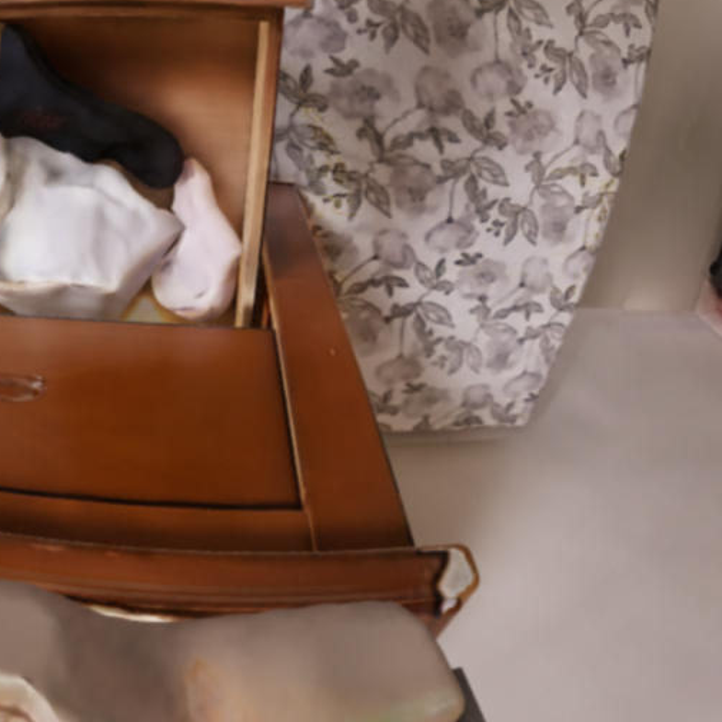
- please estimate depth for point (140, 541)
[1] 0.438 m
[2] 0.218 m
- 2
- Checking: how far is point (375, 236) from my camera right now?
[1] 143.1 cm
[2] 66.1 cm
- 2
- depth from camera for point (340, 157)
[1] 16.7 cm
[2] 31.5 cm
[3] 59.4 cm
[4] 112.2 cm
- 3
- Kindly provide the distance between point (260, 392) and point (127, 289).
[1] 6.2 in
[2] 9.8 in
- 1
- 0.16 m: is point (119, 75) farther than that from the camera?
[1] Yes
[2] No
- 1
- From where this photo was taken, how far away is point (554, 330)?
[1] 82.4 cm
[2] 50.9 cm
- 1
